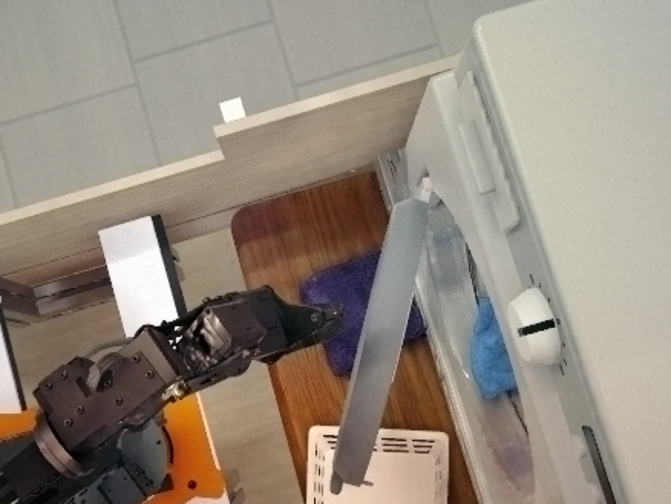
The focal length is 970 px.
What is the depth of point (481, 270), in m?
0.691
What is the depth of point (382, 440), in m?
0.999
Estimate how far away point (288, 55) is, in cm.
198.0
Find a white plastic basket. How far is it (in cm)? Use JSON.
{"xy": [412, 497], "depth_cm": 95.4}
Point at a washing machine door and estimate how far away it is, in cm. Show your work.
Position in the image: (402, 233)
Edge pixels: (350, 485), (410, 197)
Apparent size = sqrt((410 - 350)^2 + (485 - 197)^2) = 294 px
Physical size: about 23.4 cm
Depth = focal length * physical size / apparent size = 970 * 23.4 / 294 = 77.2 cm
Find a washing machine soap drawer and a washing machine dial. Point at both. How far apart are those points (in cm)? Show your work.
Washing machine soap drawer: pixel (489, 172), depth: about 62.2 cm
Washing machine dial: pixel (527, 330), depth: about 59.3 cm
Difference across the image: about 10.0 cm
Depth difference = 62.2 - 59.3 = 2.9 cm
Straight-line distance = sqrt(difference across the image^2 + depth difference^2) = sqrt(10.0^2 + 2.9^2) = 10.4 cm
